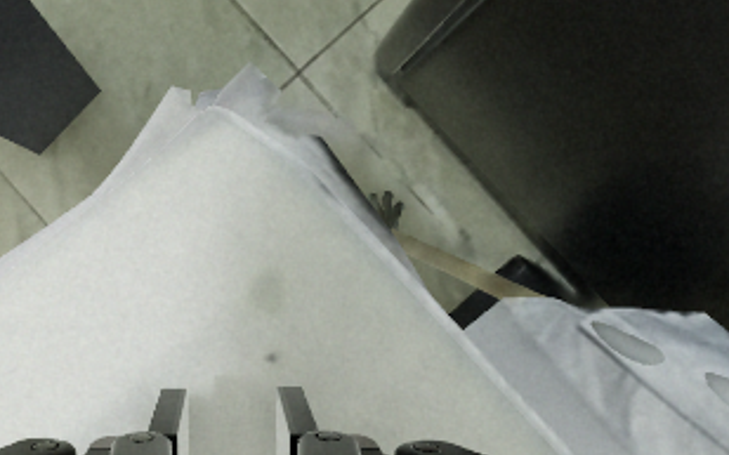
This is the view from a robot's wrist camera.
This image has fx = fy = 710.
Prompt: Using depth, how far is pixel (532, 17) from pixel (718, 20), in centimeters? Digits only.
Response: 18

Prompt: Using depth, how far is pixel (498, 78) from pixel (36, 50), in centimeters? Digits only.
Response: 49

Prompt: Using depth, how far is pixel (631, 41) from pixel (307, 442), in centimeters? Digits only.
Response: 52

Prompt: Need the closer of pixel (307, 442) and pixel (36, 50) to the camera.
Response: pixel (307, 442)

